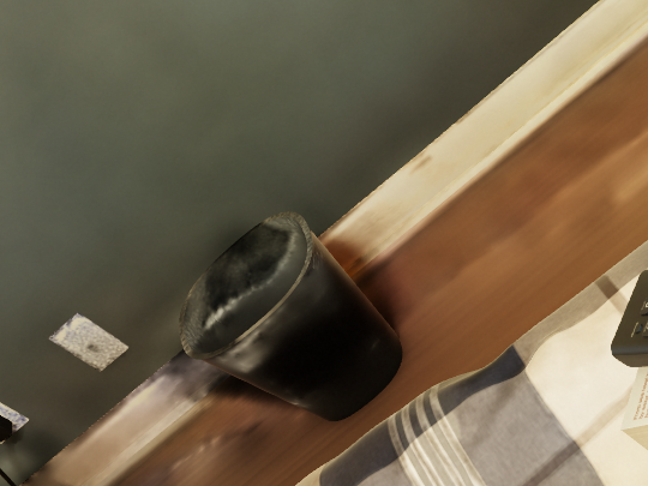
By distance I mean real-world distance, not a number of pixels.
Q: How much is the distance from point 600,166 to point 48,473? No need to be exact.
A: 4 ft
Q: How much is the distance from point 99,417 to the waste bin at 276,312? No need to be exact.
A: 2 ft
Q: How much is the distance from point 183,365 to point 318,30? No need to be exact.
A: 2 ft
